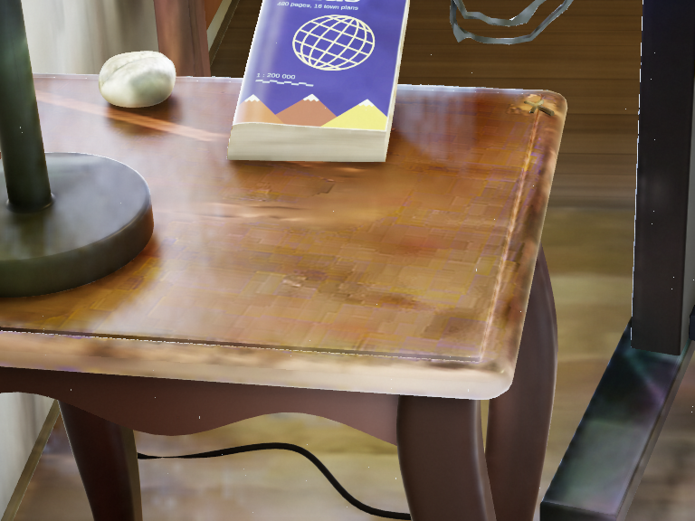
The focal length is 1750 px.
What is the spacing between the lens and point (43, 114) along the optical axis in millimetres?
1246

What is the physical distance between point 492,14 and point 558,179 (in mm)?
541

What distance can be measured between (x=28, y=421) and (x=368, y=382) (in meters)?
0.861

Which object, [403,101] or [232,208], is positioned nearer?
[232,208]

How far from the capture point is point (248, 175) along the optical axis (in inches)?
45.11

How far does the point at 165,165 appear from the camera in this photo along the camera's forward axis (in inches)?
45.86

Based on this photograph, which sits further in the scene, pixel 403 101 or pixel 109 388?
pixel 403 101

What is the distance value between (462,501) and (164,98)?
0.401m

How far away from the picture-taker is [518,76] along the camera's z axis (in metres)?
2.476

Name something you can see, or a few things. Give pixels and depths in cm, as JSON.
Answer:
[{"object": "book", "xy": [299, 78], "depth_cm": 117.0}, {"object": "stone", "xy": [131, 83], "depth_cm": 122.8}]

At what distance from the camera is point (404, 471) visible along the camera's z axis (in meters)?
1.002

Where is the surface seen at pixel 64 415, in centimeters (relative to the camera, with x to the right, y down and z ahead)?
(-22.9, 12.6, 141.7)

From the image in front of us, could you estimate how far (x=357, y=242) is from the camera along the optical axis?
3.480 ft

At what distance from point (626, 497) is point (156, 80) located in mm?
583

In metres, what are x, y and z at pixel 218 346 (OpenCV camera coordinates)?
(-0.072, 0.048, 0.970)

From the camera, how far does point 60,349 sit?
0.980 meters

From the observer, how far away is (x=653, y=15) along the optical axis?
5.074 ft

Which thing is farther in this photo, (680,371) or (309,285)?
(680,371)
